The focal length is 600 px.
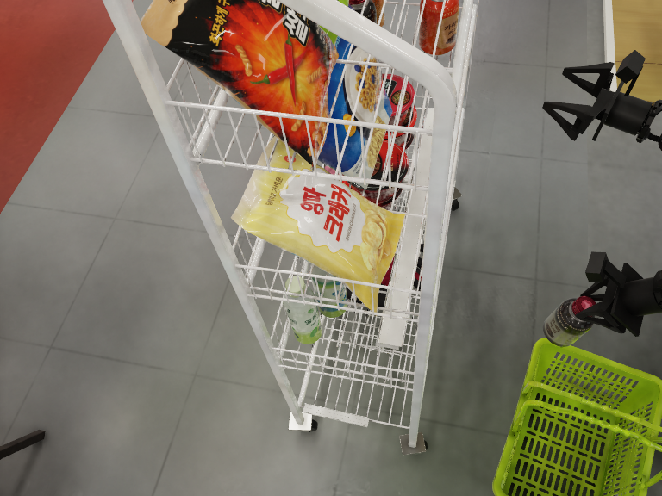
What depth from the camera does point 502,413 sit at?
135.1 centimetres

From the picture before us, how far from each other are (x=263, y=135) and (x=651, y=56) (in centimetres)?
125.8

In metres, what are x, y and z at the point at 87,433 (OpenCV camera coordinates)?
(-0.573, 0.437, 1.404)

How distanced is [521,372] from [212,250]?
86.7cm

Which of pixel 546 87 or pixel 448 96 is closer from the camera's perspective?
pixel 448 96

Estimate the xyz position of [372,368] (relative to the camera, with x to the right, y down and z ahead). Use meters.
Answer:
(0.100, 0.291, 1.433)

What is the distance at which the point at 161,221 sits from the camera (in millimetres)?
1725

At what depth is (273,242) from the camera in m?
0.74

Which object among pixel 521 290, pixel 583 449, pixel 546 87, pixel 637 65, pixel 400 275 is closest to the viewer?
pixel 637 65

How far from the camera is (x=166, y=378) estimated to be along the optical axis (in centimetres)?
146.3

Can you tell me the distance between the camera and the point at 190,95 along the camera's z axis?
2004 mm

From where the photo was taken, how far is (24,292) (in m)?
1.63

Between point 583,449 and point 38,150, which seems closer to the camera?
point 583,449

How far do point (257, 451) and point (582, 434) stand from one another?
72.2 centimetres

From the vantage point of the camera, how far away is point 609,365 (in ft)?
3.96

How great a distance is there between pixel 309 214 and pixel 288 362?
784mm

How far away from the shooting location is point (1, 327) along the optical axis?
157.8 centimetres
